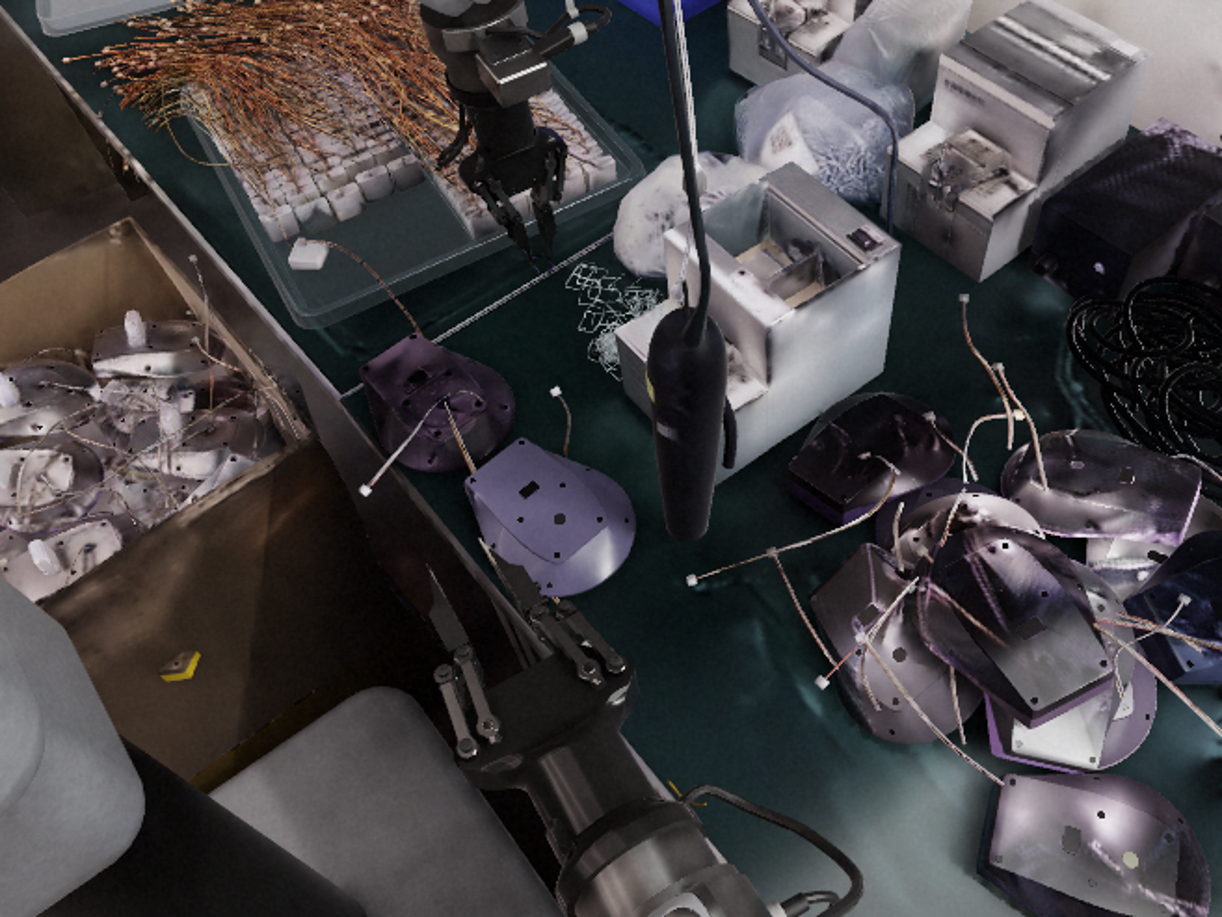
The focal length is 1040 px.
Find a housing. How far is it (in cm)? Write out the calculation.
Location: (1010, 596)
Opposite edges: (959, 532), (1058, 715)
Size in the image = √((1058 − 959)² + (715 − 532)²) = 208 px
Real size ≈ 13.7 cm
Distance from the camera = focal length × real size ÷ size in the image = 1040 × 13.7 ÷ 208 = 68.5 cm
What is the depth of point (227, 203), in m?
1.044
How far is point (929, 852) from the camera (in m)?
0.659
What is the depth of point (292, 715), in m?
1.293
